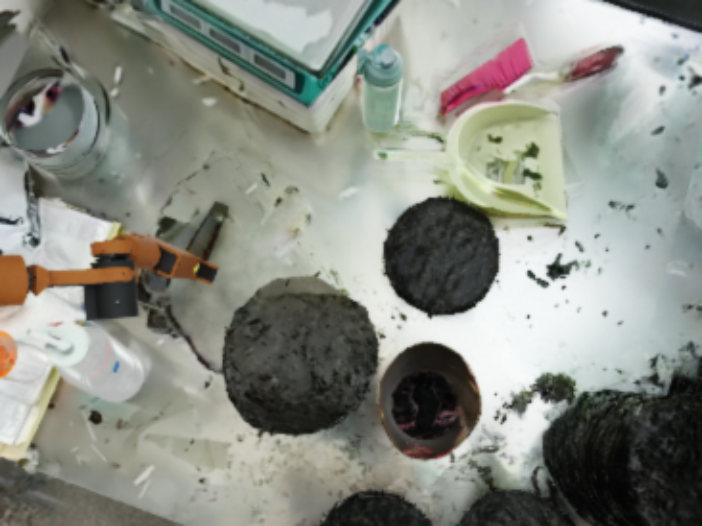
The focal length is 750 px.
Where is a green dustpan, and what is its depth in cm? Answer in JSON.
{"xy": [526, 171], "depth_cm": 140.3}
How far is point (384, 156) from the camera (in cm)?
131.4
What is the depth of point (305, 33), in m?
1.214
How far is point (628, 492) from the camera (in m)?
1.024
